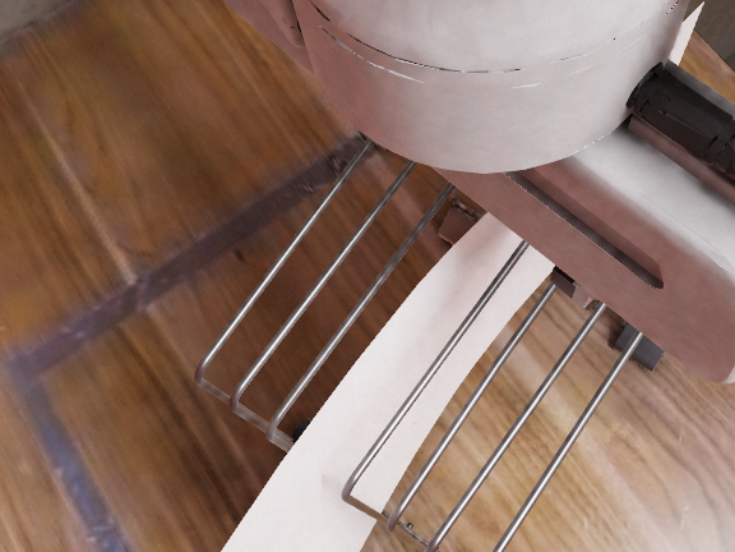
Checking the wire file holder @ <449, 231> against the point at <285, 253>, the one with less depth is the point at <285, 253>.
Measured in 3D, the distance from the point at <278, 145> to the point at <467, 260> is 30.1 centimeters.
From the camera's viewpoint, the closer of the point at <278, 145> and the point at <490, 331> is the point at <490, 331>.
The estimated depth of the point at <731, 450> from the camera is 56.8 centimeters.
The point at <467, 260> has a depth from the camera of 39.4 centimeters.
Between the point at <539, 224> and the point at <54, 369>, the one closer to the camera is the point at <539, 224>.
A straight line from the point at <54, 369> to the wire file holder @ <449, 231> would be 26.4 centimeters long.
